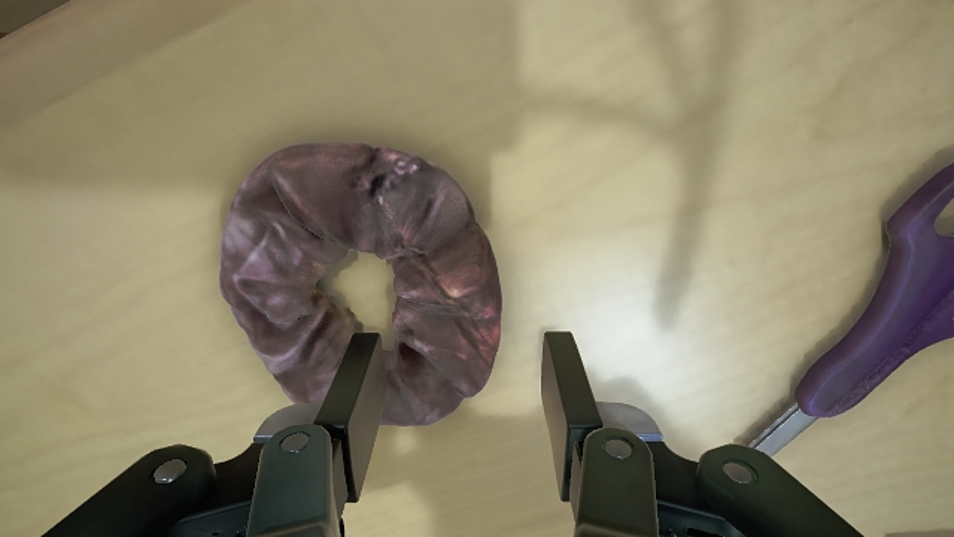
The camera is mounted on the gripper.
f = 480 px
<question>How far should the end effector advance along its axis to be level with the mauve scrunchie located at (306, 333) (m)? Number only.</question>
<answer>0.033</answer>
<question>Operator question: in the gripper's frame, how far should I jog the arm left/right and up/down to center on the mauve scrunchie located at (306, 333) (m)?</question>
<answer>left: 0.056, down: 0.012</answer>
